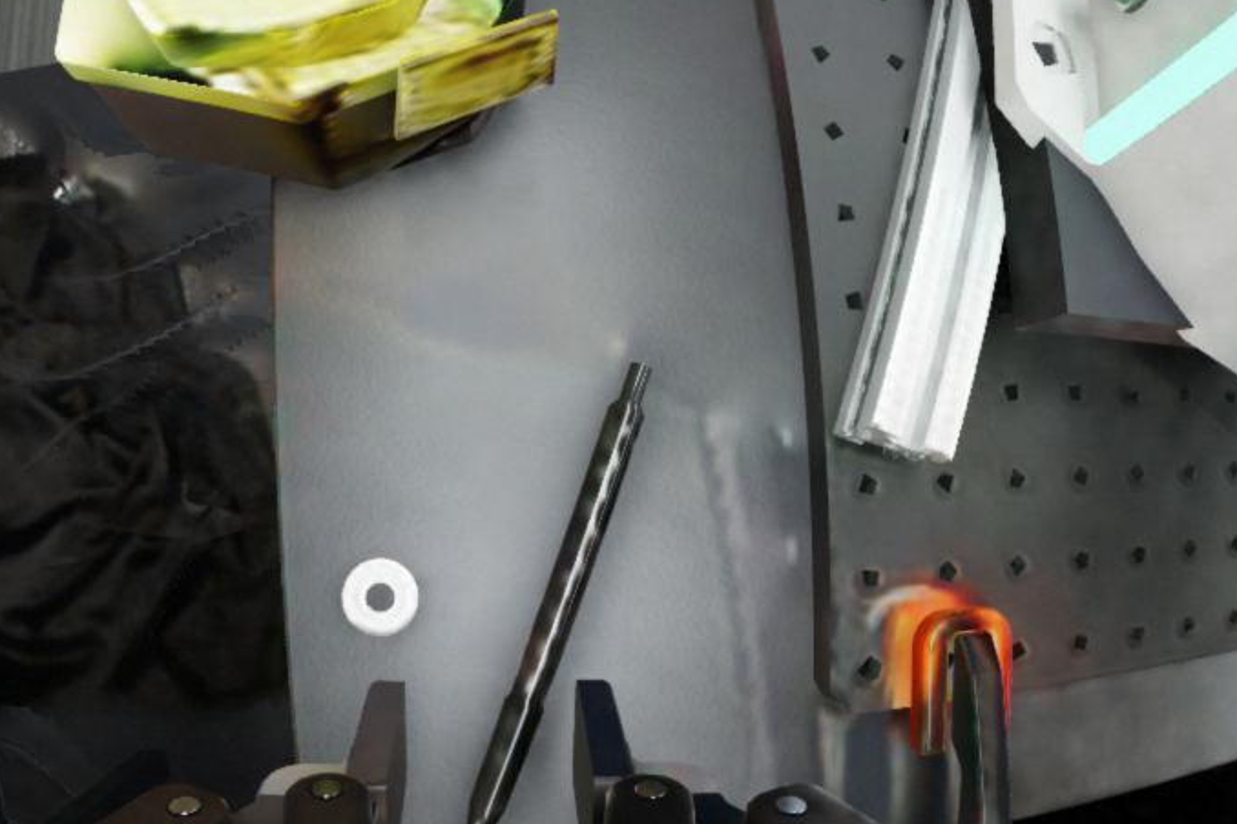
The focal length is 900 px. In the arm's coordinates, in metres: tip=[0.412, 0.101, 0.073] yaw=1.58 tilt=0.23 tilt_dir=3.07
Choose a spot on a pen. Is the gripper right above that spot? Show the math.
Pen: pixel (535, 686)
Spot straight below the gripper: (483, 656)
Offset right in the picture ≈ 0.013 m
Offset up in the picture ≈ -0.006 m
Picture right, in the arm's axes = (cos(yaw), sin(yaw)) = (cos(1.58), sin(1.58)) = (-0.009, 1.000)
Picture up, in the arm's axes = (-sin(yaw), cos(yaw)) = (-1.000, -0.009)
Move = offset right * picture right + offset up * picture up = 0.013 * (-0.009, 1.000) + (-0.006) * (-1.000, -0.009) = (0.006, 0.013) m
Target = tip + move = (0.412, 0.101) + (0.006, 0.013) = (0.418, 0.114) m
Distance to move = sqrt(0.006^2 + 0.013^2) = 0.014 m
Lined up (within 0.02 m)? 0.014 < 0.02, so yes
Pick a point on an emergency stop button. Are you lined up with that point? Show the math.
Emergency stop button: pixel (256, 24)
Spot straight below the gripper: (483, 656)
Offset right in the picture ≈ -0.048 m
Offset up in the picture ≈ 0.139 m
Picture right, in the arm's axes = (cos(yaw), sin(yaw)) = (cos(1.58), sin(1.58)) = (-0.009, 1.000)
Picture up, in the arm's axes = (-sin(yaw), cos(yaw)) = (-1.000, -0.009)
Move = offset right * picture right + offset up * picture up = -0.048 * (-0.009, 1.000) + 0.139 * (-1.000, -0.009) = (-0.139, -0.049) m
Target = tip + move = (0.412, 0.101) + (-0.139, -0.049) = (0.273, 0.052) m
Distance to move = sqrt((-0.139)^2 + (-0.049)^2) = 0.147 m
Lined up (within 0.02 m)? 0.147 >= 0.02, so no
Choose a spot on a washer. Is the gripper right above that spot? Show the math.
Washer: pixel (374, 622)
Spot straight below the gripper: (483, 656)
Offset right in the picture ≈ -0.029 m
Offset up in the picture ≈ 0.009 m
Picture right, in the arm's axes = (cos(yaw), sin(yaw)) = (cos(1.58), sin(1.58)) = (-0.009, 1.000)
Picture up, in the arm's axes = (-sin(yaw), cos(yaw)) = (-1.000, -0.009)
Move = offset right * picture right + offset up * picture up = -0.029 * (-0.009, 1.000) + 0.009 * (-1.000, -0.009) = (-0.009, -0.029) m
Target = tip + move = (0.412, 0.101) + (-0.009, -0.029) = (0.403, 0.072) m
Distance to move = sqrt((-0.009)^2 + (-0.029)^2) = 0.030 m
Lined up (within 0.02 m)? 0.030 >= 0.02, so no
